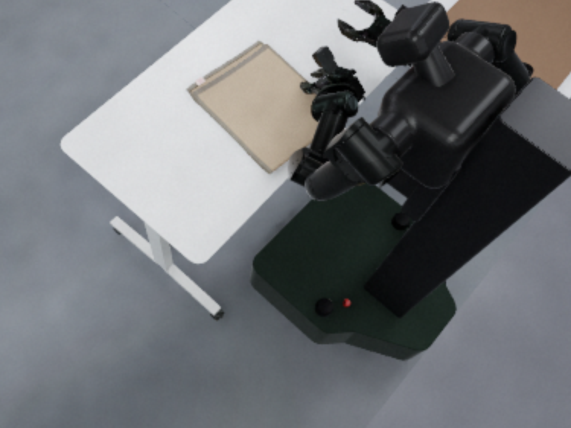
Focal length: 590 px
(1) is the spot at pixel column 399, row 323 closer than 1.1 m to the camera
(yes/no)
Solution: no
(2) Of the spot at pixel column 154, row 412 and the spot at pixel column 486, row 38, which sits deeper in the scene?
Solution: the spot at pixel column 154, row 412
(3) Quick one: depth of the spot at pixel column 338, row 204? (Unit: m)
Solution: ~2.32 m
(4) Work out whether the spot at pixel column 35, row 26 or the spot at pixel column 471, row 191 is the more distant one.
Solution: the spot at pixel column 35, row 26
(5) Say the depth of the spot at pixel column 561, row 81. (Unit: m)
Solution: ~2.97 m
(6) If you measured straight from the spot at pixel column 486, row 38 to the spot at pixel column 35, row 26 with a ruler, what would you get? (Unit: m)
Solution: ~2.37 m
